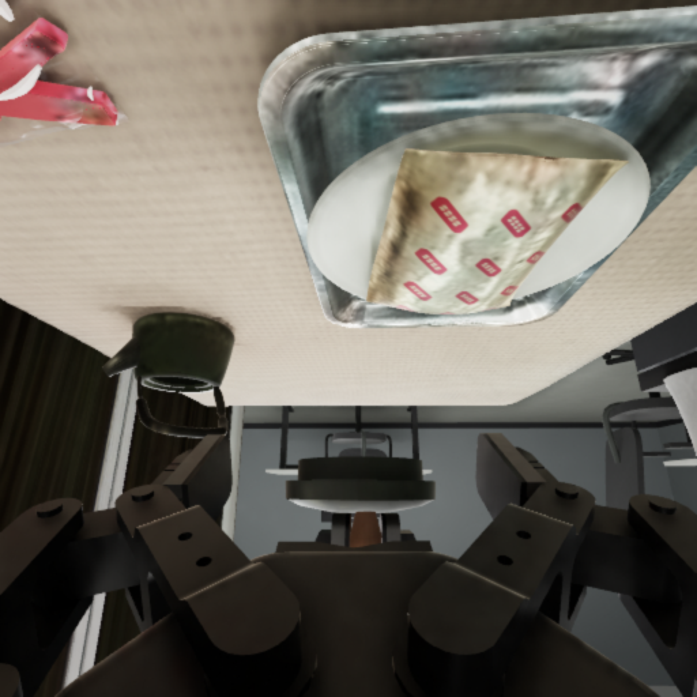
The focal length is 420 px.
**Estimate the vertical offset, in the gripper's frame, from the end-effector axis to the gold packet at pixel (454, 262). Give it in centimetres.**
up 6.9

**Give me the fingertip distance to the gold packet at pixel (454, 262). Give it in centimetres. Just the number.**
13.0

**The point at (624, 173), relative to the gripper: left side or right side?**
right

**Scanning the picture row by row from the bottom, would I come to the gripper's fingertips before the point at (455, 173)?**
yes

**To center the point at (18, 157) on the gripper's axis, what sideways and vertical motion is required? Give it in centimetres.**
left 17.0; up 12.1

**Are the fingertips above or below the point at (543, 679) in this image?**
above

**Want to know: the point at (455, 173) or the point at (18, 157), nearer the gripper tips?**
point at (455, 173)

